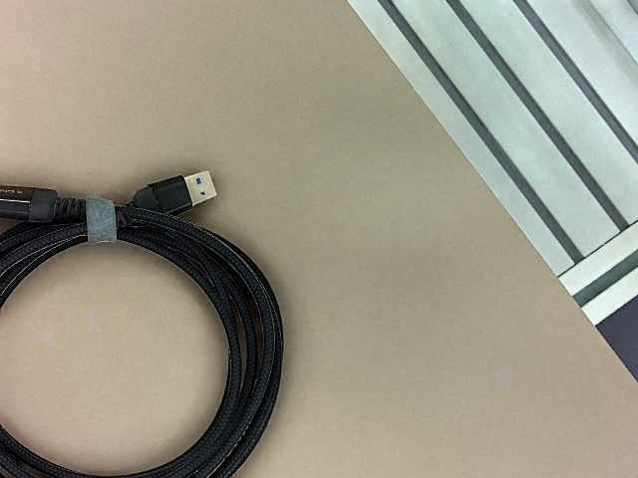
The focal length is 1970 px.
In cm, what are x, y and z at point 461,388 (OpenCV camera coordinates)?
(5.8, 6.2, 81.0)

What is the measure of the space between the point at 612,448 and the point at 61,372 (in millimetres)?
228

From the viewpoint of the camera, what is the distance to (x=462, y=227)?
828 mm

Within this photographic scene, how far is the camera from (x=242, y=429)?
2.558 ft

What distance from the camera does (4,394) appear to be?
785mm

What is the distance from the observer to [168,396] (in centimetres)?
79.3

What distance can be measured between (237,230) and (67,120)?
3.32 inches

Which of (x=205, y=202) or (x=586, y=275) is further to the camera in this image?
(x=586, y=275)

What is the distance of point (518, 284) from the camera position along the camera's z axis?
825 mm

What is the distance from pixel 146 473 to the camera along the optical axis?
2.549 ft

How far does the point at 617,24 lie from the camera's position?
3.266 feet

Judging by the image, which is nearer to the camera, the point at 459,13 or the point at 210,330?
the point at 210,330

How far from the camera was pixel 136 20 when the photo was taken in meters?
0.833

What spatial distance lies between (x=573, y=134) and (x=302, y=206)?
22.0cm

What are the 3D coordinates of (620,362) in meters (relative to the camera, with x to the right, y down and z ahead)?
(0.126, 0.052, 0.822)

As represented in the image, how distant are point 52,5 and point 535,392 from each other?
26.0 cm

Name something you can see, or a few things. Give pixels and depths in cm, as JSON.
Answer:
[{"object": "black coiled cable", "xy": [225, 429], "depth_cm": 78.1}]
